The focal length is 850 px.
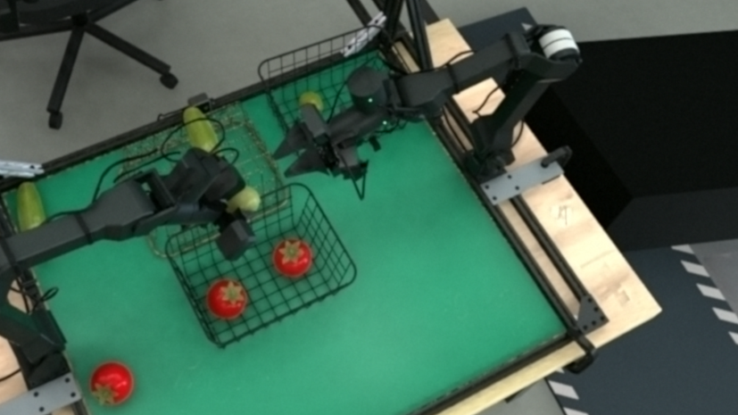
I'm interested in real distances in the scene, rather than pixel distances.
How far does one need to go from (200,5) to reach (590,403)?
1.735 meters

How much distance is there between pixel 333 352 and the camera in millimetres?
1534

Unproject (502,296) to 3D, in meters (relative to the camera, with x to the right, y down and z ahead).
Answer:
(0.253, 0.169, 1.629)

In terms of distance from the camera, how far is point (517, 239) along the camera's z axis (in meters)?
1.676

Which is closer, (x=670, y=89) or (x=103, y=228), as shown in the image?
(x=103, y=228)

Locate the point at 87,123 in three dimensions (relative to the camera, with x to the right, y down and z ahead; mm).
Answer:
(-860, -257, 2535)

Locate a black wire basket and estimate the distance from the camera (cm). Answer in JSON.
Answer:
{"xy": [279, 317], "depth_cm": 142.1}

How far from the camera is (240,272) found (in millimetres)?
1580

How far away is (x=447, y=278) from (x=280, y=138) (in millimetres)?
441

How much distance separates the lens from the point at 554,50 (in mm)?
1390

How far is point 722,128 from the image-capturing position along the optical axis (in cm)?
233.5

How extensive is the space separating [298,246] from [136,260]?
0.308 metres

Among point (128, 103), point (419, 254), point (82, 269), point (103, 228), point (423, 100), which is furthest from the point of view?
point (128, 103)

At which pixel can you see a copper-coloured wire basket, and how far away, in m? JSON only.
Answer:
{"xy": [254, 137], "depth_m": 1.710}

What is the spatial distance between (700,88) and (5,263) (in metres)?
1.956

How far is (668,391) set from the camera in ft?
7.811

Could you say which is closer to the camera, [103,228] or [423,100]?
[103,228]

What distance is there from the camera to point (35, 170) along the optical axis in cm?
158.8

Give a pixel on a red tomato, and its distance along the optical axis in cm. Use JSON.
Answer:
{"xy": [110, 376], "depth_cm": 139.2}

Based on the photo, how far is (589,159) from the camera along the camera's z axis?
90.51 inches
